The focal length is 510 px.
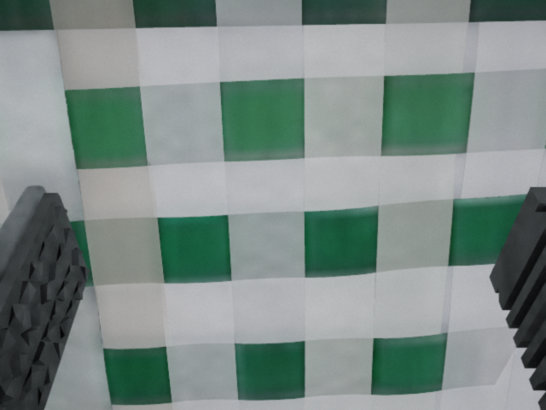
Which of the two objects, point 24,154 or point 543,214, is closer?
point 543,214

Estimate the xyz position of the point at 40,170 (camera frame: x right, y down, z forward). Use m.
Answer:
(-0.053, -0.008, 0.117)

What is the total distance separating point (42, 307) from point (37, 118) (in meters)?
0.05

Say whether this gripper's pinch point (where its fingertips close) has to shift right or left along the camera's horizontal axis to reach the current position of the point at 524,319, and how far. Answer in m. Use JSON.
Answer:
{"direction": "right", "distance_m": 0.039}

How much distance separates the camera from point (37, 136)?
0.376 feet

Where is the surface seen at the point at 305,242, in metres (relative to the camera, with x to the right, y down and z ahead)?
(0.008, 0.009, 0.123)

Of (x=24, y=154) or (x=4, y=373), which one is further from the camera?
(x=24, y=154)

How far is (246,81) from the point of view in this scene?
0.11 m

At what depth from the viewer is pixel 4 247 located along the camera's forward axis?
0.252ft

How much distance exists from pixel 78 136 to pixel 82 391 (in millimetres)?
67

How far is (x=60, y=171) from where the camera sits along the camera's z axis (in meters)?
0.12

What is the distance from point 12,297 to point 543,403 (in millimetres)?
83

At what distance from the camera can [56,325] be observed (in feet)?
0.29

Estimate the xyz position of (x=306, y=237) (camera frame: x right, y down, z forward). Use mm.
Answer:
(8, 8, 123)

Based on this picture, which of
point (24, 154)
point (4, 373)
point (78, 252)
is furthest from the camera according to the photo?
point (24, 154)

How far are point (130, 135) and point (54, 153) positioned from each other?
18mm

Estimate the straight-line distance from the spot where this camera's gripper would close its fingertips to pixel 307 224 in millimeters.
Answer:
27

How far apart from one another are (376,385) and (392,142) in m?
0.06

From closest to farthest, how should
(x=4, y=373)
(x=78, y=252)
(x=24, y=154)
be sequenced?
(x=4, y=373), (x=78, y=252), (x=24, y=154)

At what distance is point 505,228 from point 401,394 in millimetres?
51

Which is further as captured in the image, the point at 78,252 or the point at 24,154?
the point at 24,154

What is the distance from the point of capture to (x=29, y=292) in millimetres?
75

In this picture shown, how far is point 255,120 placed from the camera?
0.11 metres

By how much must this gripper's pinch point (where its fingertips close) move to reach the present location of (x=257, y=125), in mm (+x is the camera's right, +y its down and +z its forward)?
(-8, -23, 19)

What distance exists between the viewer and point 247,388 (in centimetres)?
13.5

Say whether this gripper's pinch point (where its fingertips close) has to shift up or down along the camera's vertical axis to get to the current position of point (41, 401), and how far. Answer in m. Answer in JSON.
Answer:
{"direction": "down", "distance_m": 0.025}

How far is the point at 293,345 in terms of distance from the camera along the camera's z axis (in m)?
0.13
